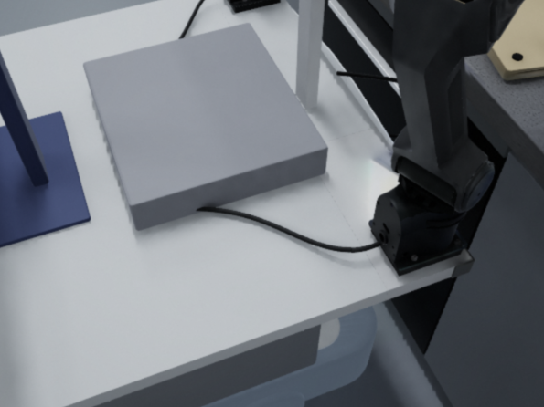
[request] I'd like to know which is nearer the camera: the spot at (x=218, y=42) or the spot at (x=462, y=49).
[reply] The spot at (x=462, y=49)
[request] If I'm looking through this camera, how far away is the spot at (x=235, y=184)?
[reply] Roughly 81.5cm
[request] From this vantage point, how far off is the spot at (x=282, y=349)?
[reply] Roughly 111.1cm
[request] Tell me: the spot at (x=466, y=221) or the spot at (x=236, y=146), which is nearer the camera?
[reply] The spot at (x=236, y=146)
